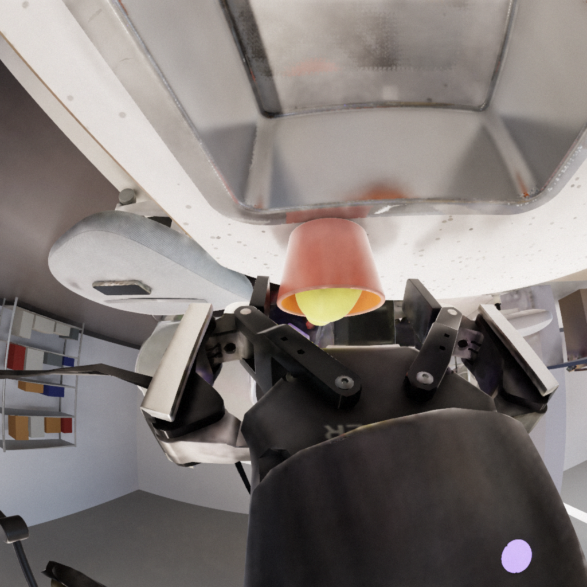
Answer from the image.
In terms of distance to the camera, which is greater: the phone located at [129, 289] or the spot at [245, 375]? The spot at [245, 375]
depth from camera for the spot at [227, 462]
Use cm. Approx. 8 cm
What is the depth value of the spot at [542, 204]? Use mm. Approx. 112 mm
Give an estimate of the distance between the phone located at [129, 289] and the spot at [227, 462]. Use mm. Approx. 594 mm
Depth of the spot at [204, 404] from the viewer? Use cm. Approx. 8 cm
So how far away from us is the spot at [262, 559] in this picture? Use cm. Approx. 3 cm
